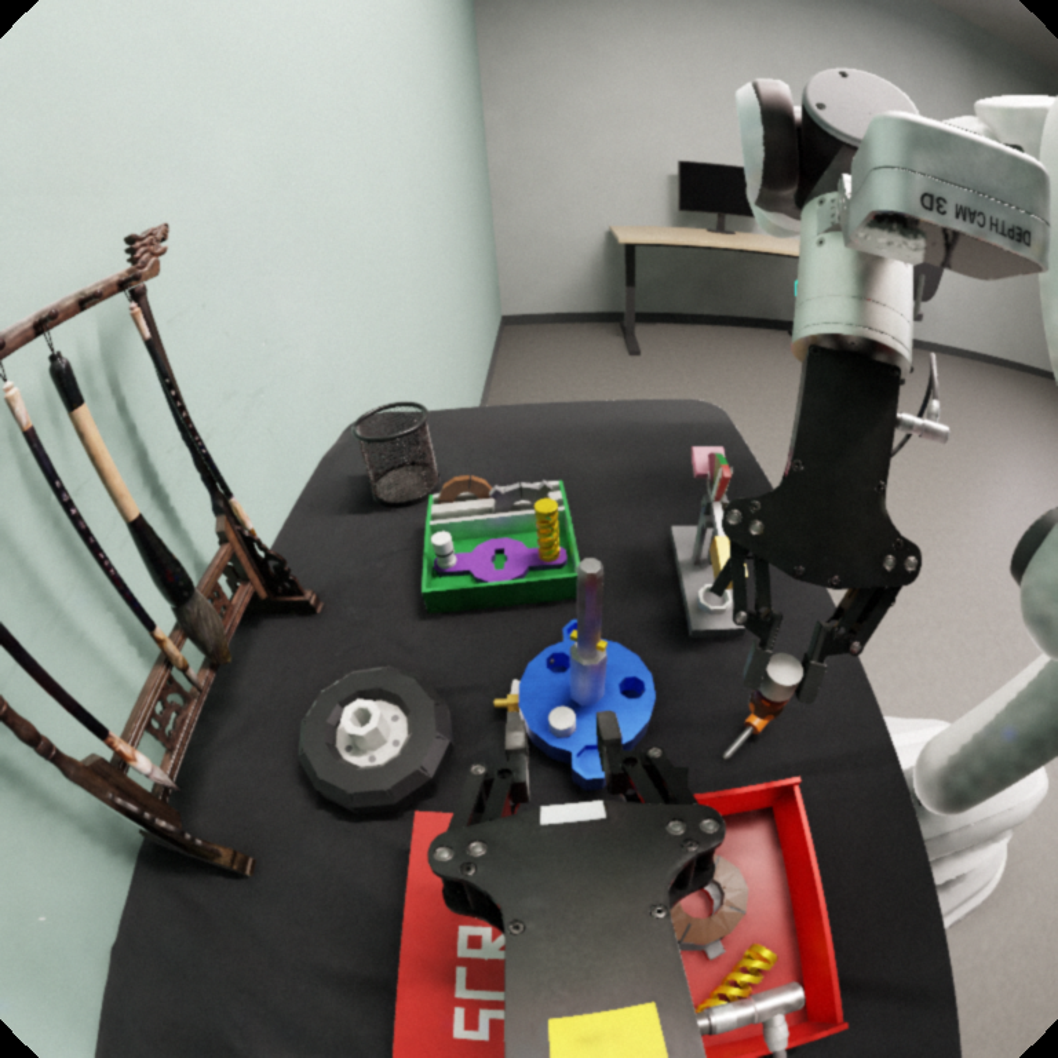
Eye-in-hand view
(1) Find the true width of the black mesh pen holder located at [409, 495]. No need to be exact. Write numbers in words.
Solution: eight centimetres
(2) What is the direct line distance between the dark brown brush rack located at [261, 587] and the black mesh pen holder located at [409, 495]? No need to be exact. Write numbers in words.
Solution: twenty-one centimetres
